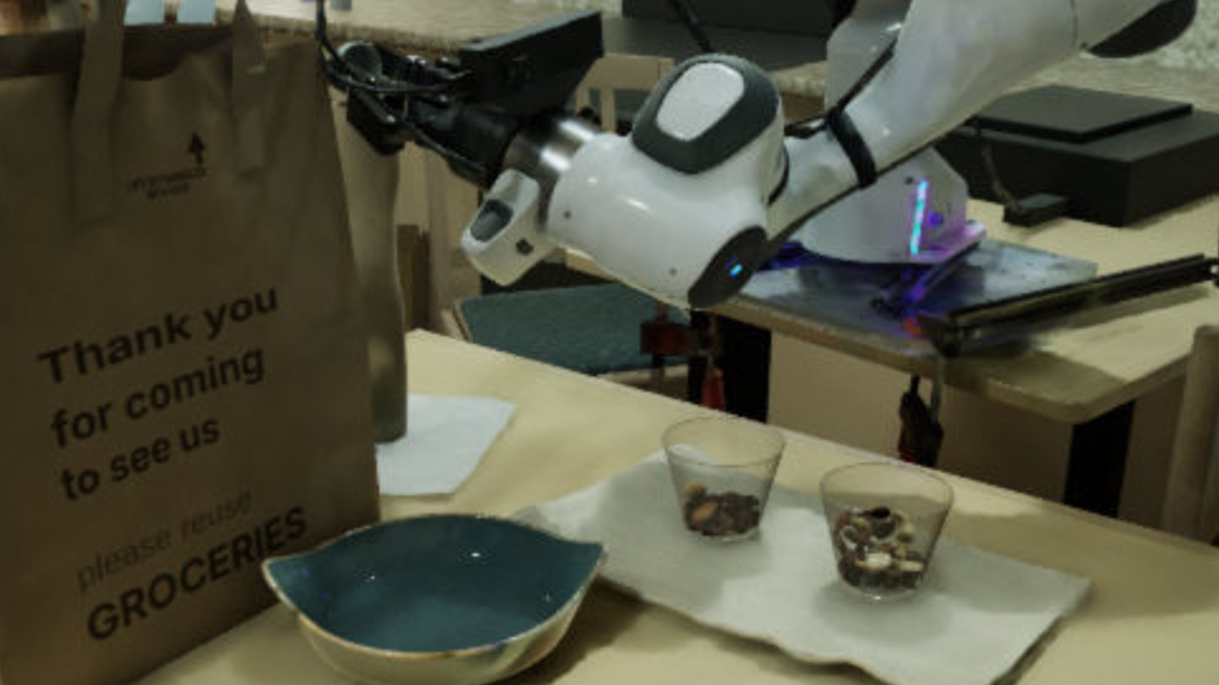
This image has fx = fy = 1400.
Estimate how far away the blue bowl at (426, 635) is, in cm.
84.2
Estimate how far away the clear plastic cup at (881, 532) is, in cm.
89.5
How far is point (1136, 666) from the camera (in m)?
0.87
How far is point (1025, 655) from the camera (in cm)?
87.1
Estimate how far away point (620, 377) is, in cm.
225.8
